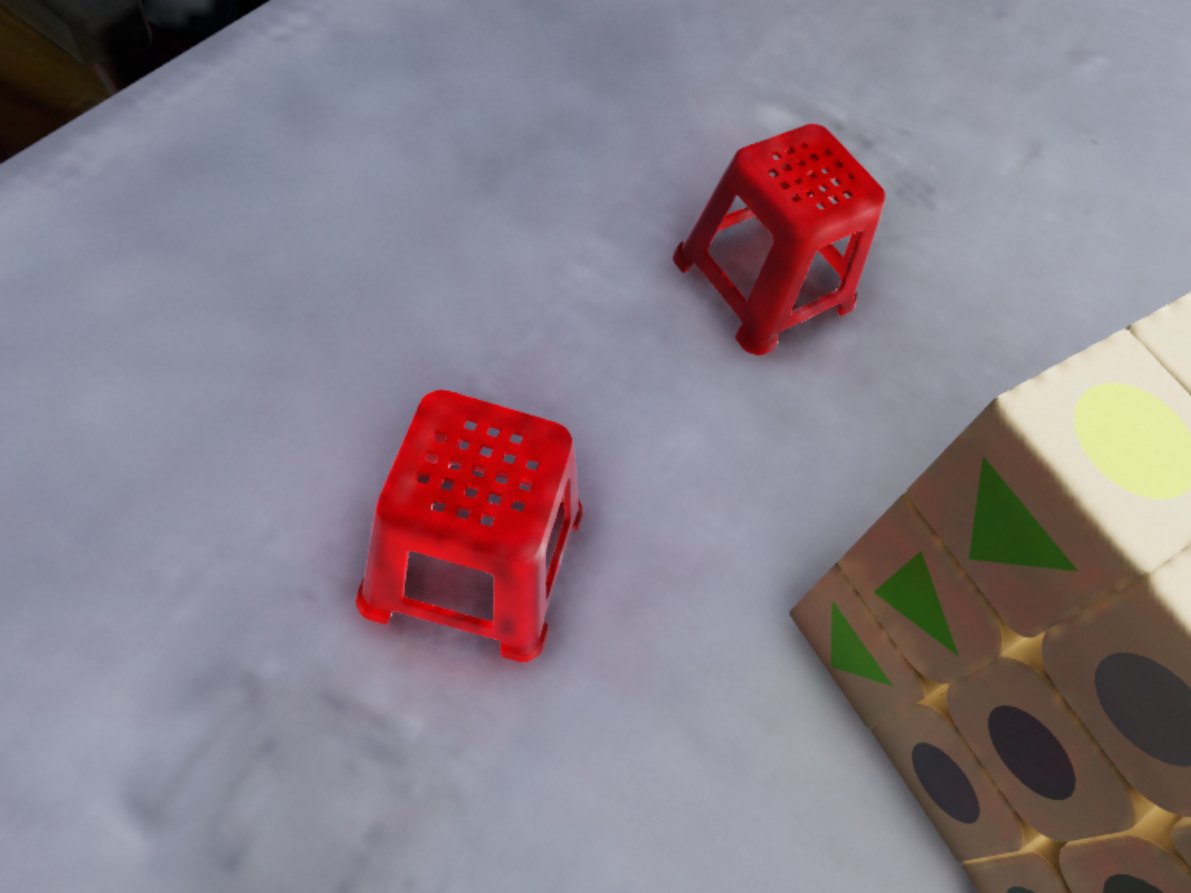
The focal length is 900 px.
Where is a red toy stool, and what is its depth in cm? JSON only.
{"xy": [413, 527], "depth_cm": 14.9}
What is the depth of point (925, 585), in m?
0.149
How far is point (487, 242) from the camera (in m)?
0.231
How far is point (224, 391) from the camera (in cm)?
19.7
